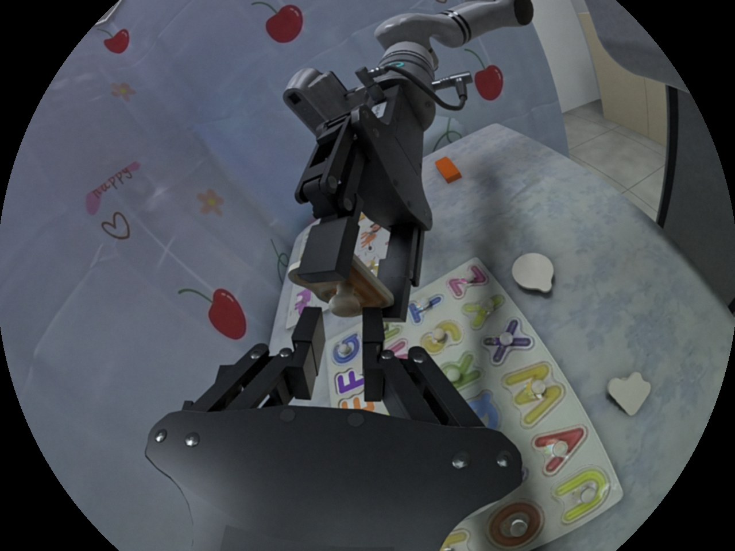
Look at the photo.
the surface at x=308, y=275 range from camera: 86 millimetres
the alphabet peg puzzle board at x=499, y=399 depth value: 178 millimetres
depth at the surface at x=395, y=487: 37 millimetres
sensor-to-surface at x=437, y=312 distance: 272 millimetres
